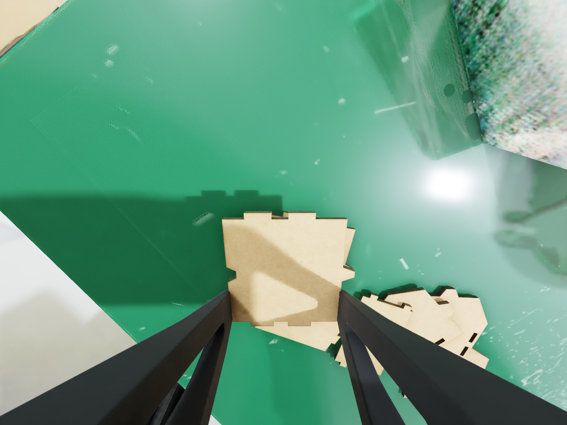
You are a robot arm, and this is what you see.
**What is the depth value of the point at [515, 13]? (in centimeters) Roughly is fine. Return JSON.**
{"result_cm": 7}

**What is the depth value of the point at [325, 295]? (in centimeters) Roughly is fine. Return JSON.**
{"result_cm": 9}

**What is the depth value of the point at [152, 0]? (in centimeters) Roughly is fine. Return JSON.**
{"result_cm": 9}

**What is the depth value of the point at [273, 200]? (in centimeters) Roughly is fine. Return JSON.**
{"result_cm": 11}

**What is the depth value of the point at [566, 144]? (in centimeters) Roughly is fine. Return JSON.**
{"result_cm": 8}

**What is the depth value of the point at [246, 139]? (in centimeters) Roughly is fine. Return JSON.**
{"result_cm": 10}

